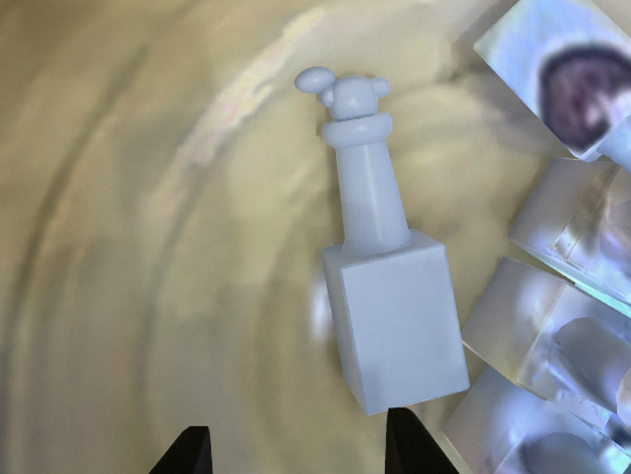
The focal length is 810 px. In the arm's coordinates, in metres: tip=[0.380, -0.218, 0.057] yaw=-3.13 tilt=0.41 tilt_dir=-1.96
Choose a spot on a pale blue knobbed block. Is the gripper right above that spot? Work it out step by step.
Pale blue knobbed block: pixel (562, 368)
Where the gripper would land: (248, 309)
Offset right in the image: about 0.061 m
Offset up in the image: about -0.007 m
Image right, in the arm's axes = (cos(yaw), sin(yaw)) = (cos(-3.13), sin(-3.13)) = (-1.000, -0.012)
Image up, in the arm's axes = (-sin(yaw), cos(yaw)) = (0.012, -1.000)
Move = offset right * image right + offset up * image up = 0.061 * (-1.000, -0.012) + (-0.007) * (0.012, -1.000) = (-0.061, 0.006) m
Target = tip + move = (0.380, -0.218) + (-0.061, 0.006) = (0.319, -0.212) m
Distance to move = sqrt((-0.061)^2 + 0.006^2) = 0.061 m
Lined up (within 0.02 m)? 0.061 >= 0.02, so no
